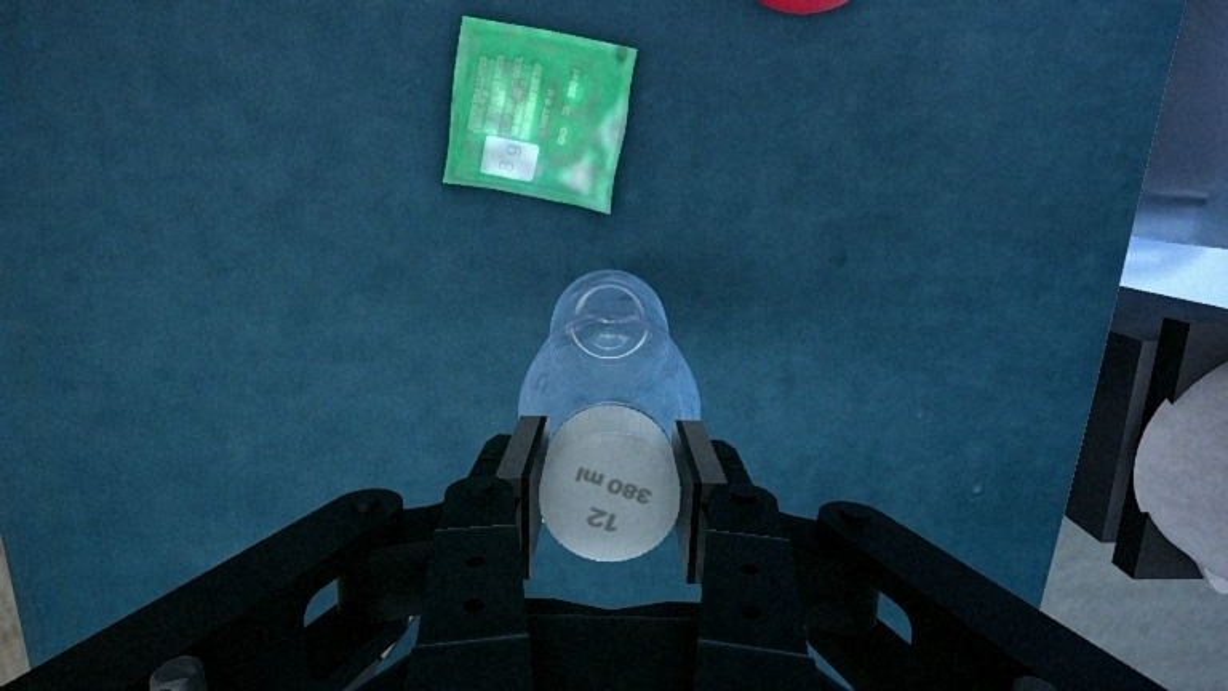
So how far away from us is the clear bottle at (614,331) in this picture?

That's 0.181m.

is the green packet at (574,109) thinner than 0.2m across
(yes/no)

Yes

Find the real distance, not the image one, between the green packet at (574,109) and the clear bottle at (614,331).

~0.212m

